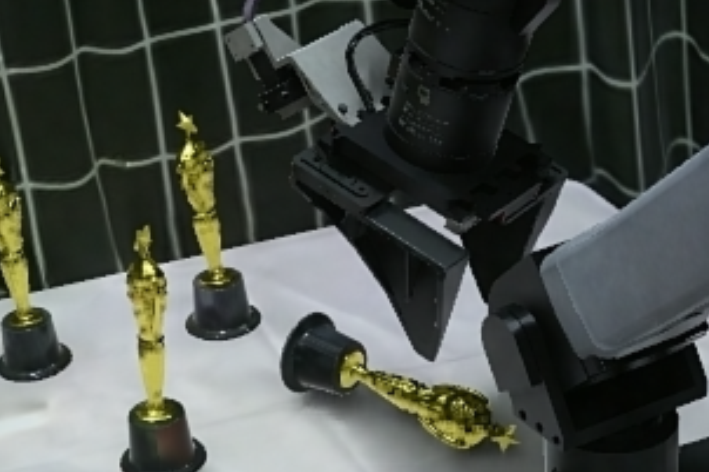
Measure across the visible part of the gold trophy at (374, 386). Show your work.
Physical size ≈ 12.8 cm
Opposite edges: (286, 341), (481, 440)
Size in the image = √((481 − 286)² + (440 − 341)²) = 219 px
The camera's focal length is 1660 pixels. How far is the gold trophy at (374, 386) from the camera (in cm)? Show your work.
Depth = focal length × physical size ÷ size in the image = 1660 × 12.8 ÷ 219 = 97.0 cm
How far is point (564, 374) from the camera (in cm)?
75.3
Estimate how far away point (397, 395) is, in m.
0.936
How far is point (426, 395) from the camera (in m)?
0.928
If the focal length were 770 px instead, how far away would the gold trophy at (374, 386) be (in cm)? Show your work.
Depth = focal length × physical size ÷ size in the image = 770 × 12.8 ÷ 219 = 45.0 cm
